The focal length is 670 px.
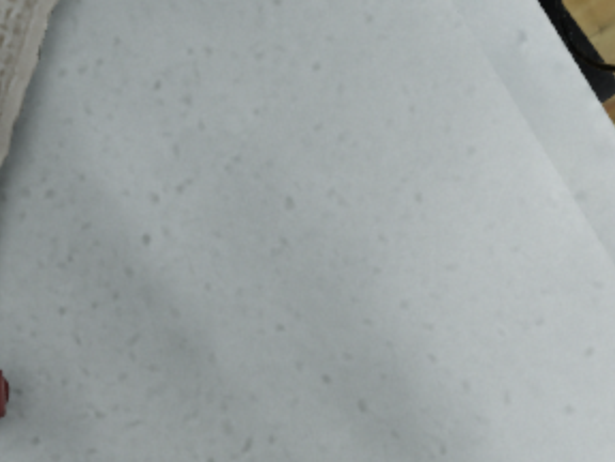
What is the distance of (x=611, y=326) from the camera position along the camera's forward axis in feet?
0.599

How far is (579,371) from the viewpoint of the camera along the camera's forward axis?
185 millimetres

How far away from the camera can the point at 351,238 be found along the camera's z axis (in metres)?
0.188

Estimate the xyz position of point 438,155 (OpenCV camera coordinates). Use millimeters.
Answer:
(37, -21, 183)

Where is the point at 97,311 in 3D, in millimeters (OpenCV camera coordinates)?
(-59, 22, 198)

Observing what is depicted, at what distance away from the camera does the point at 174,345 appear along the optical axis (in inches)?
7.73

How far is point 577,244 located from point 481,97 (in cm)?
4.9

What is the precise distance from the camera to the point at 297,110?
185mm

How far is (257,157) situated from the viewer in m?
0.188

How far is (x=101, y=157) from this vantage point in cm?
19.3

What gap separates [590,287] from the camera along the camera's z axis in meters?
0.182

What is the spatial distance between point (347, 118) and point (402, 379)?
0.075m

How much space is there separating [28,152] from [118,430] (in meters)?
0.083

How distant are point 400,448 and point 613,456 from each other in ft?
0.196

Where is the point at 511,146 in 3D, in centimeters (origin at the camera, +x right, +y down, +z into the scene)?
(5.7, -2.3, 18.0)

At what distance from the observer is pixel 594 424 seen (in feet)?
0.610

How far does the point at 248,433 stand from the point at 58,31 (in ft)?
0.410
